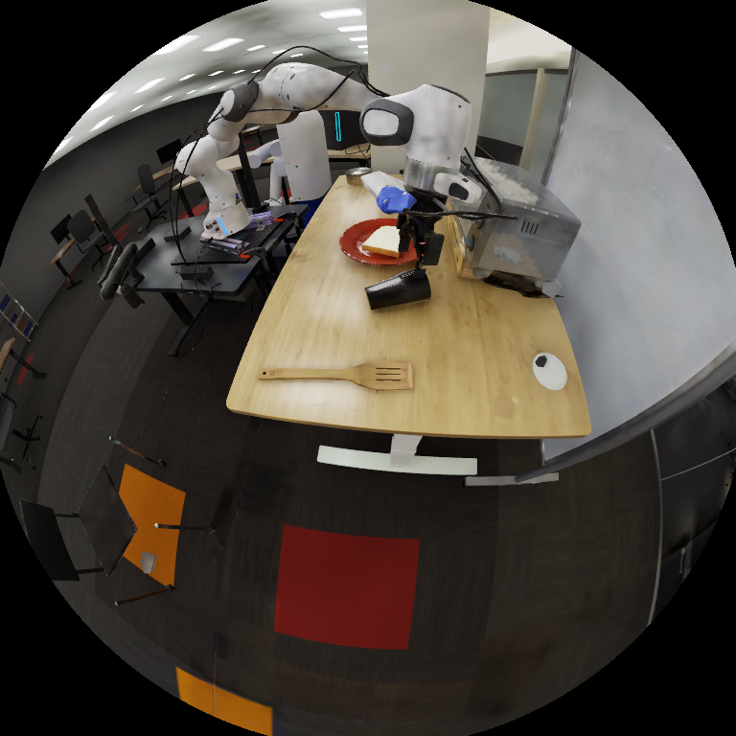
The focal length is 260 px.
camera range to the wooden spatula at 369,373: 48 cm
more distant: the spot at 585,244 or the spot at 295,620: The spot at 295,620
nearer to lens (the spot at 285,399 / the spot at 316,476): The spot at 285,399
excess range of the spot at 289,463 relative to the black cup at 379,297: 64 cm
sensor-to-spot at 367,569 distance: 90 cm
